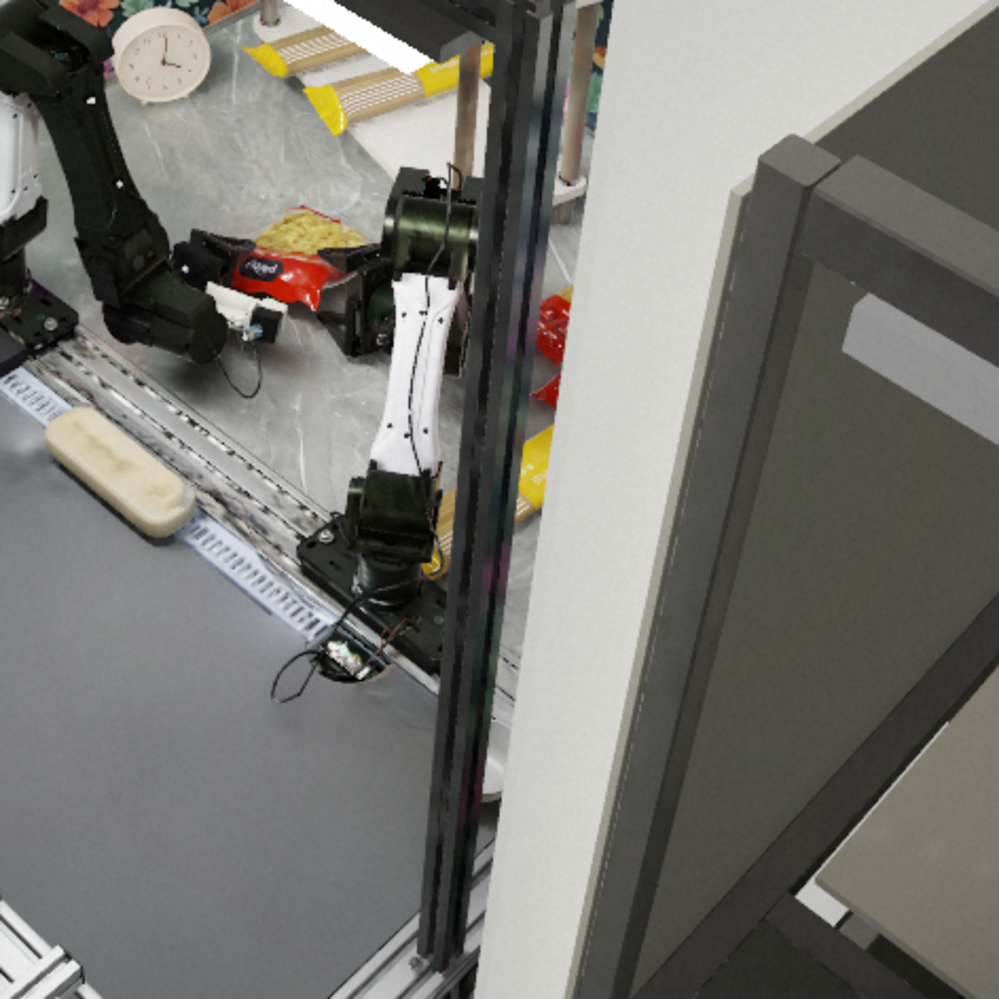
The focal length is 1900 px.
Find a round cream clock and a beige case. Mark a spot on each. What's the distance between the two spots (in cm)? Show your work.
Round cream clock: at (159, 39), depth ≈ 241.9 cm
Beige case: at (79, 441), depth ≈ 198.9 cm
Difference in the image plane ≈ 48.4 cm
Depth difference = 241.9 - 198.9 = 43.0 cm
Total distance = √(difference in the image plane² + depth difference²) = √(48.4² + 43.0²) = 64.7 cm
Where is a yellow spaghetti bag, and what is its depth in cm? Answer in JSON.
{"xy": [297, 49], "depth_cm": 242.8}
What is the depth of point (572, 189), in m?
2.322
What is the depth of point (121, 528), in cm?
196.2
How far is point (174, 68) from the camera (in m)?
2.458
